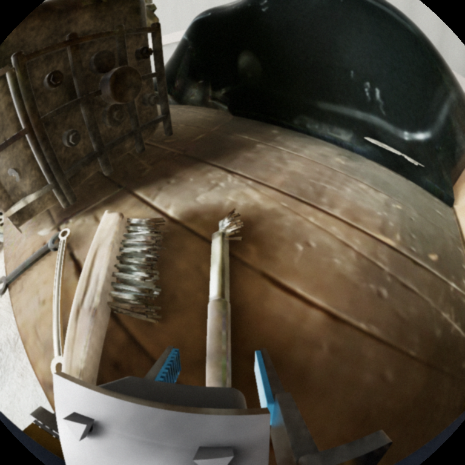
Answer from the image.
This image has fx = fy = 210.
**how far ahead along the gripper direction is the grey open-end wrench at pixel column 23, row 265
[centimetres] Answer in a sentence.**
The remaining forward travel before the fingers are even with the grey open-end wrench at pixel column 23, row 265 is 4.3 centimetres.

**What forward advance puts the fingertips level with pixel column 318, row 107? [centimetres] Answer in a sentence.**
The axial distance from the jaws to pixel column 318, row 107 is 18.2 centimetres.

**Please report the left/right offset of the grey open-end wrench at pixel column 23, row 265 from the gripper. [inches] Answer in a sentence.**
The side-to-side move that centers the gripper on the grey open-end wrench at pixel column 23, row 265 is 9.5 inches left.

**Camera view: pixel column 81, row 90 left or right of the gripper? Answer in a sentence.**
In the photo, pixel column 81, row 90 is found to the left of the gripper.

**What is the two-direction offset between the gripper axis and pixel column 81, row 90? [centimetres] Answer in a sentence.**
To line the gripper up with pixel column 81, row 90 in its own frame, it should move 17.1 centimetres left and 25.1 centimetres up.

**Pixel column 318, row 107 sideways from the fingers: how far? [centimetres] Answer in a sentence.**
Measured left/right from the fingertips, pixel column 318, row 107 sits 16.8 centimetres right.

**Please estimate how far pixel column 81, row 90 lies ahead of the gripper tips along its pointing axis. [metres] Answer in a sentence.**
The axial distance from the jaws to pixel column 81, row 90 is 0.034 metres.

